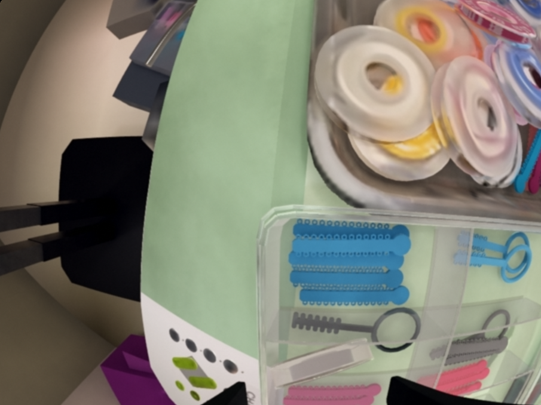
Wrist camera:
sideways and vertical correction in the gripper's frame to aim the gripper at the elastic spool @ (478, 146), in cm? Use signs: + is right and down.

[+7.1, -10.0]

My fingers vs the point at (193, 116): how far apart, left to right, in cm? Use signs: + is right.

-7.6

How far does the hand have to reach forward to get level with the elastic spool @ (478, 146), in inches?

0.3

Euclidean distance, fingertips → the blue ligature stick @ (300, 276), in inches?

2.3

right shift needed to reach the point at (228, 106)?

No.

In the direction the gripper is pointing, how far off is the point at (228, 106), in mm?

60

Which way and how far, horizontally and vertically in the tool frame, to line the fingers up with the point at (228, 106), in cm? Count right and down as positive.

[-4.9, -13.4]

